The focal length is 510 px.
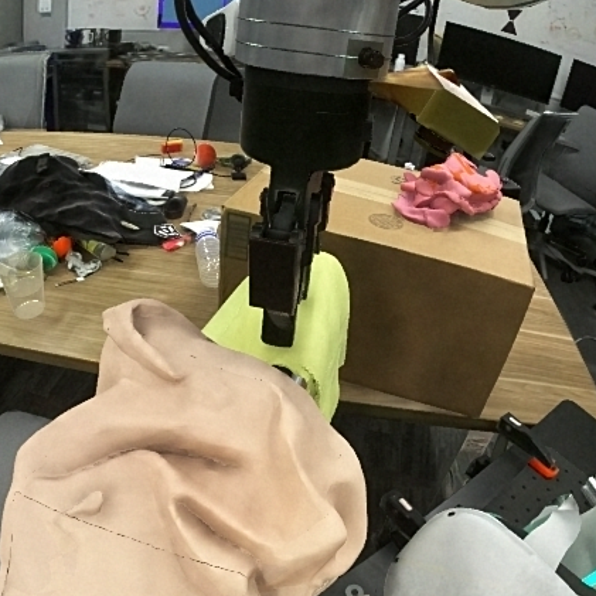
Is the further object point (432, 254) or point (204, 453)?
point (432, 254)

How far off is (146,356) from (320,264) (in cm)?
23.5

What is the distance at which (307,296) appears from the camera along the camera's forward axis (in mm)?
390

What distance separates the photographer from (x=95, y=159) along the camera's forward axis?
158.6 centimetres

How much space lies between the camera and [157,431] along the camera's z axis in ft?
0.690

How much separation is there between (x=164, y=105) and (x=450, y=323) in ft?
5.280

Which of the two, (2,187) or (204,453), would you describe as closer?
(204,453)

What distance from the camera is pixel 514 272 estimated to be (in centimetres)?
66.8

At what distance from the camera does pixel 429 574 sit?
27.5 centimetres

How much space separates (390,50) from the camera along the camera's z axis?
255 millimetres

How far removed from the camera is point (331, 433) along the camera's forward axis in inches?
9.03

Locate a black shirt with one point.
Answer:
(53, 197)

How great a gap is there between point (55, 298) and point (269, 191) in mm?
804

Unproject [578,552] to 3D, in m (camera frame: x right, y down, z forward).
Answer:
(0.279, 0.250, 0.409)

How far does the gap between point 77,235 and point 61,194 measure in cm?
16.1

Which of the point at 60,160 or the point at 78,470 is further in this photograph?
the point at 60,160

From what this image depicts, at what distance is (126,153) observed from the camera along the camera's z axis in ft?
5.401

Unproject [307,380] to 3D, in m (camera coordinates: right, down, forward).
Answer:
(0.007, 0.055, 0.338)

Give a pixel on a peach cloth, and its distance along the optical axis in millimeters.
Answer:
(96, 542), 185 millimeters
